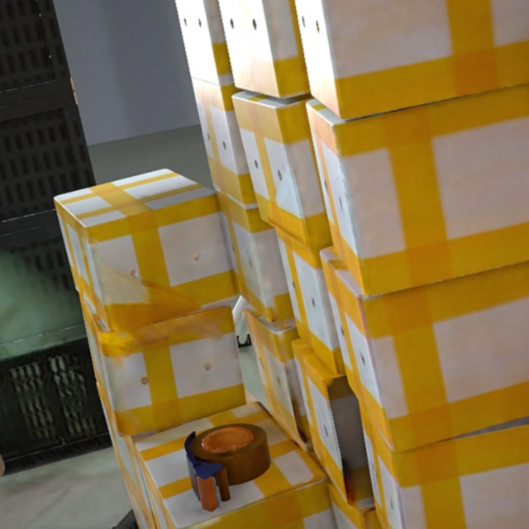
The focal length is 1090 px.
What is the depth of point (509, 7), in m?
1.028
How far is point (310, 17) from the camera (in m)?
1.111
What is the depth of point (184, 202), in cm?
170.9
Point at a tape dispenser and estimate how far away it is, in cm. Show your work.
Pixel: (229, 464)
Edges: (189, 474), (270, 457)
Apparent size = sqrt((270 - 189)**2 + (474 - 457)**2) = 83 px
Actual size ~ 12.0 cm
Depth = focal length * actual size / apparent size = 1090 * 12.0 / 83 = 157.6 cm
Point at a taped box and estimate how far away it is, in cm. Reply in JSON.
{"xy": [152, 276], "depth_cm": 171.5}
